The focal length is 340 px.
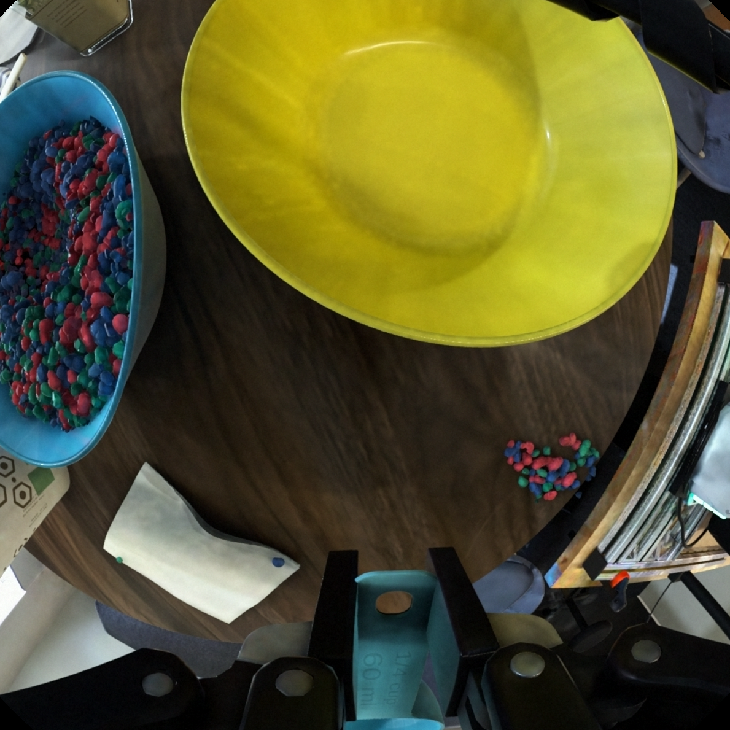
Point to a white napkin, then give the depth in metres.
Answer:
[142,521], 0.181 metres

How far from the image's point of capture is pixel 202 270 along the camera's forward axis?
0.147 meters

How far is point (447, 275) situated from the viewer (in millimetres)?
123

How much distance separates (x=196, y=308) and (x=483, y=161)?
0.503 feet

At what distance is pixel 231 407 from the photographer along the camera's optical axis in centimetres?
16.6

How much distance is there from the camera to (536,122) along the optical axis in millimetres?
123

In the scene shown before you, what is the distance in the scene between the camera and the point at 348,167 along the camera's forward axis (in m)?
0.132

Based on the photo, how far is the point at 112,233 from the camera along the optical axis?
101 millimetres

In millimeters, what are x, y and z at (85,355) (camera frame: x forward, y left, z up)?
(111, 117, 3)

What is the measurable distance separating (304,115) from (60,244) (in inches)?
5.64

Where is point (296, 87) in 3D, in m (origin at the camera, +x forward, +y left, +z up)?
(0.110, 0.029, 0.118)

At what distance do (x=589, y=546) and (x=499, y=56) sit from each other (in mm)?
576

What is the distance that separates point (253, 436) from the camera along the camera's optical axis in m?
0.170

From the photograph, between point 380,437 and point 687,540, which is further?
point 687,540

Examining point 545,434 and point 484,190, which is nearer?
point 484,190

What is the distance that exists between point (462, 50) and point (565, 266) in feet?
0.400

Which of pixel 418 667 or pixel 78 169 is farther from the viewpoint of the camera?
pixel 78 169

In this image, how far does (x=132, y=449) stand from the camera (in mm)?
172
